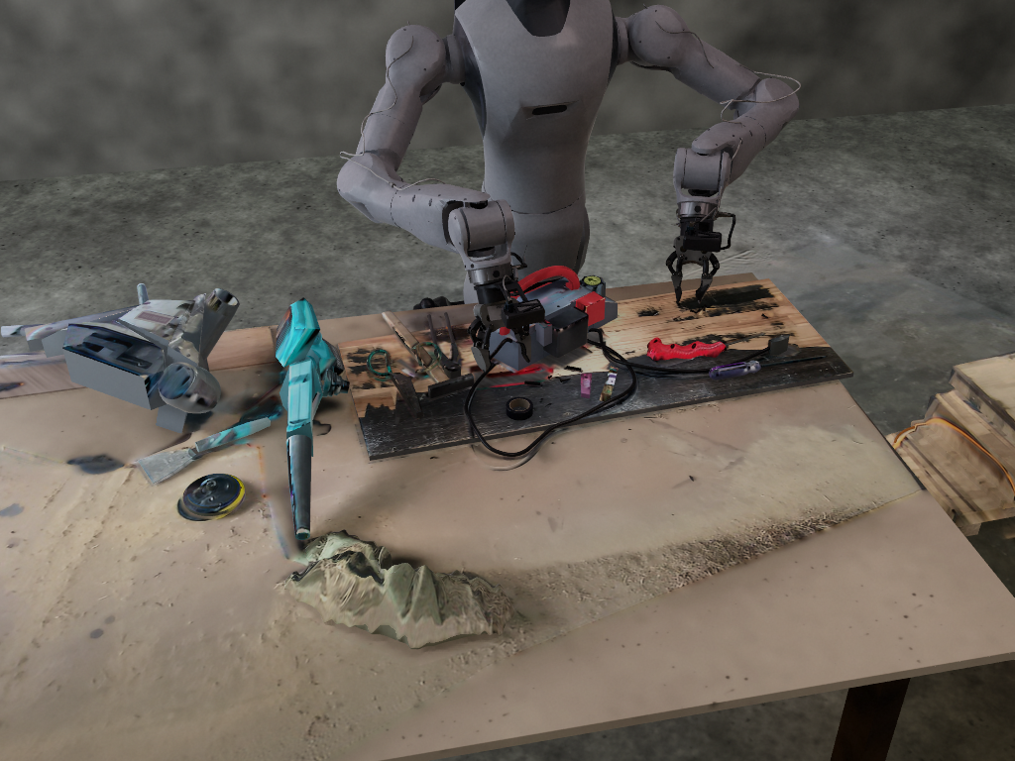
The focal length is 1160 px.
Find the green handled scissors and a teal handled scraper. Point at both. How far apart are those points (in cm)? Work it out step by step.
Green handled scissors: pixel (405, 381), depth: about 210.5 cm
Teal handled scraper: pixel (169, 465), depth: about 195.5 cm
Difference across the image: about 40.9 cm
Depth difference = 210.5 - 195.5 = 15.0 cm
Distance = sqrt(difference across the image^2 + depth difference^2) = sqrt(40.9^2 + 15.0^2) = 43.6 cm
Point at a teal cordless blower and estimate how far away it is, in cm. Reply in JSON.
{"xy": [302, 348], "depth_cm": 196.7}
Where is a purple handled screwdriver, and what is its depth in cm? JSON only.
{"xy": [752, 367], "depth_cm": 213.5}
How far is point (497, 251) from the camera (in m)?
2.598
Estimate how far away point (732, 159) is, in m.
2.194
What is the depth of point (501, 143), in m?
2.367
